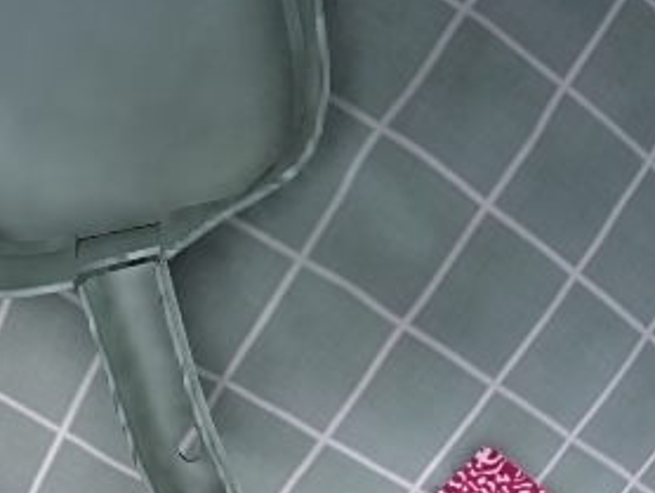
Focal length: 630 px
[request] In this picture, how far from the camera is the spot at column 434, row 34?
[reply] Approximately 18.3 centimeters.
[request] Distance, the spot at column 338, row 15 to the spot at column 585, row 281?
[reply] I'd say 11.6 centimeters.
[request] Estimate the camera's range to the light green dustpan located at column 142, row 88.
[reply] The light green dustpan located at column 142, row 88 sits about 17.8 centimeters away.
[request] If I'm looking through this camera, how far away is the spot at column 401, row 303?
[reply] I'd say 19.6 centimeters.
[request] the depth at the spot at column 196, row 8?
[reply] About 17.5 centimeters from the camera.
[request] how far away is the light green dustpan located at column 142, row 88 from the spot at column 29, row 376
[reply] It comes to 10.3 centimeters.
[request] What distance separates the spot at column 29, row 376 from the camera?
[reply] Roughly 19.3 centimeters from the viewpoint.
